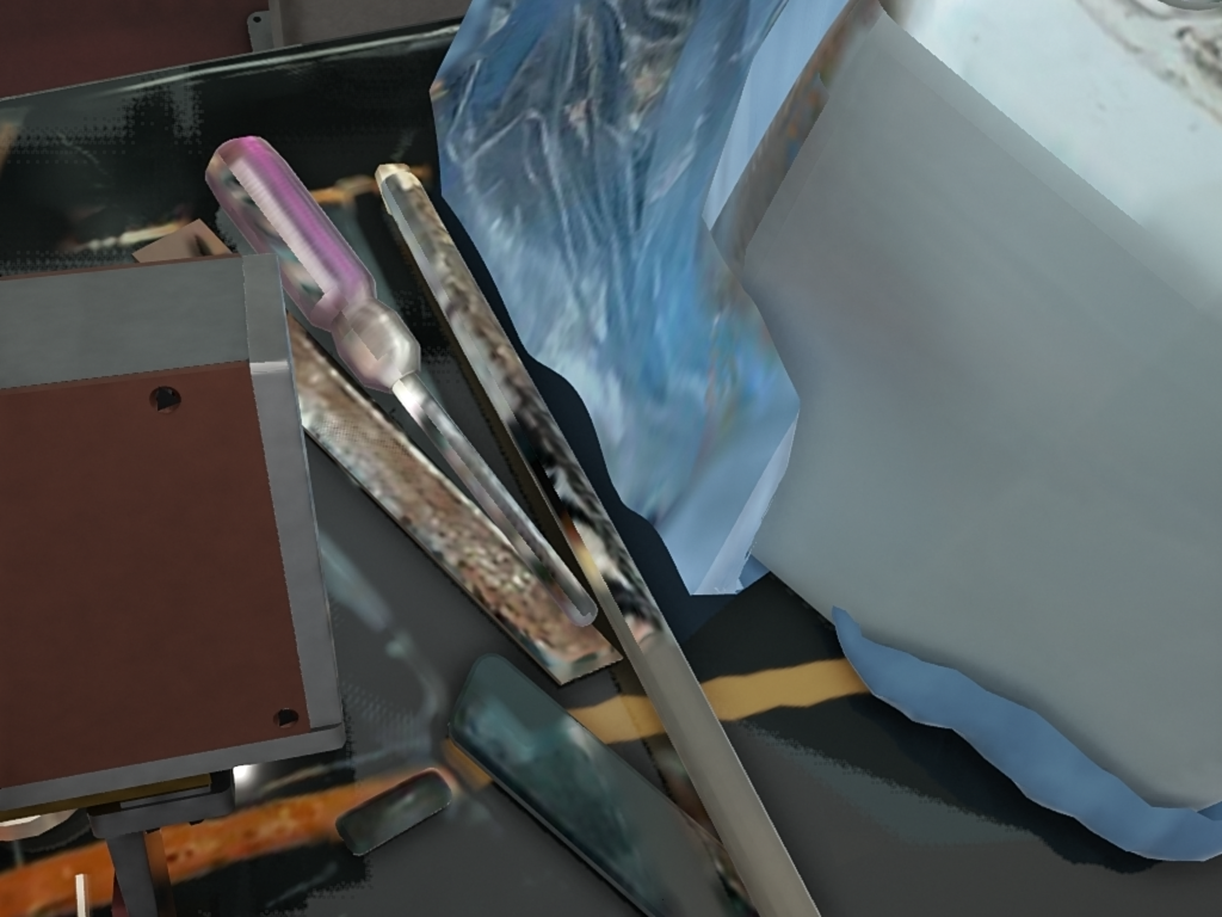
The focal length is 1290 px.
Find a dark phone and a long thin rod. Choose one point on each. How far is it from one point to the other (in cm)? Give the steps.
Dark phone: at (612, 835), depth ≈ 36.6 cm
Long thin rod: at (739, 798), depth ≈ 36.1 cm
Gap across the image ≈ 3.7 cm
Depth gap = 36.6 - 36.1 = 0.5 cm
Distance = √(gap across the image² + depth gap²) = √(3.7² + 0.5²) = 3.7 cm
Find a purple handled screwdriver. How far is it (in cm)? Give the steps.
Position in the image: (375, 332)
Edge pixels: (222, 144), (589, 623)
Apparent span = √((589 - 222)² + (623 - 144)²) = 603 px
True span ≈ 19.4 cm
Distance from the camera = focal length × true span / apparent span = 1290 × 19.4 / 603 = 41.5 cm
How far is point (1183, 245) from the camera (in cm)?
24.5
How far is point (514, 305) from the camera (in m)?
0.390
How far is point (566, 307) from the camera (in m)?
0.377
